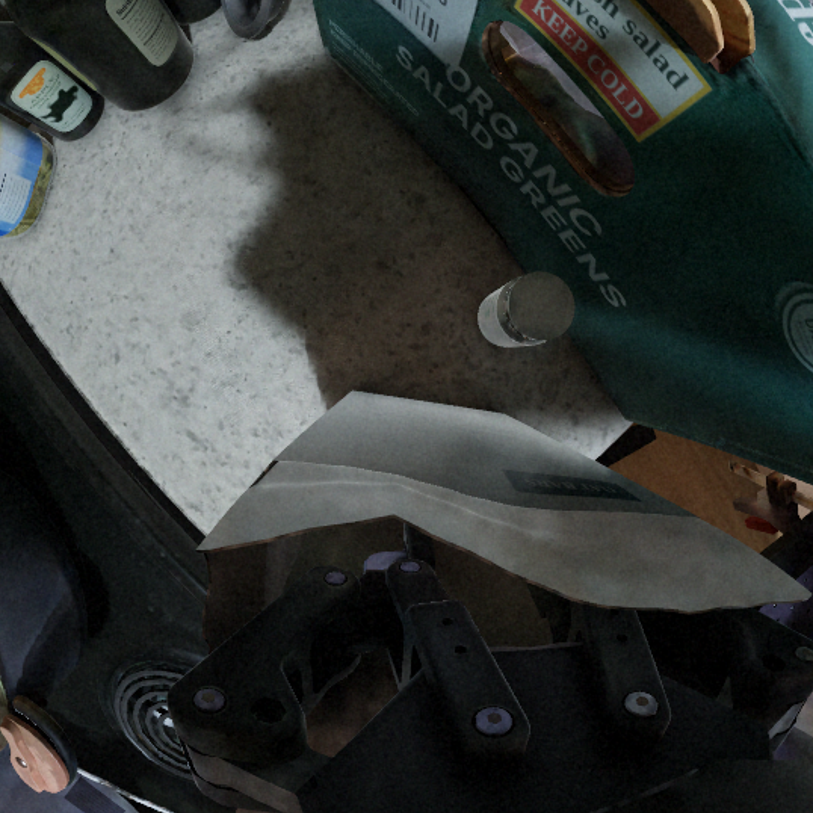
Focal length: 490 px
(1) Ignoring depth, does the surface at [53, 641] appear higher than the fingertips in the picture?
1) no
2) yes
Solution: 1
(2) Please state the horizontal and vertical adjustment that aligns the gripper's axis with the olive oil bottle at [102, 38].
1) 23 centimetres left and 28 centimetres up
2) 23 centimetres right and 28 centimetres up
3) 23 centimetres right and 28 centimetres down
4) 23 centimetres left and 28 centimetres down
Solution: 1
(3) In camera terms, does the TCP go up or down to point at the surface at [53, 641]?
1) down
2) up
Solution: 1
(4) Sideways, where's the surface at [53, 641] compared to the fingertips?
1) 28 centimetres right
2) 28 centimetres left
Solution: 2
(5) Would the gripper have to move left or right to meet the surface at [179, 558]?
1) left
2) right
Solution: 1
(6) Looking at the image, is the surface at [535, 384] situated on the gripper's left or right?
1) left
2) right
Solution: 2
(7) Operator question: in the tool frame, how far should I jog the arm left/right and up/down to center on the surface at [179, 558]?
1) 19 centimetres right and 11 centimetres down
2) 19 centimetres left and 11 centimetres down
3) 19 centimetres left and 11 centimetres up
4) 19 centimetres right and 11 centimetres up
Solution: 2
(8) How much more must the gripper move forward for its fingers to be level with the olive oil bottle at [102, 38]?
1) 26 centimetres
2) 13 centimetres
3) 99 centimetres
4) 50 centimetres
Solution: 2
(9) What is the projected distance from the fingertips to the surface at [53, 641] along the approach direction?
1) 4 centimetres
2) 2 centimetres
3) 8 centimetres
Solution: 3
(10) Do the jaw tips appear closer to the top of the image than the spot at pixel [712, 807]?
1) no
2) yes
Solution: 2
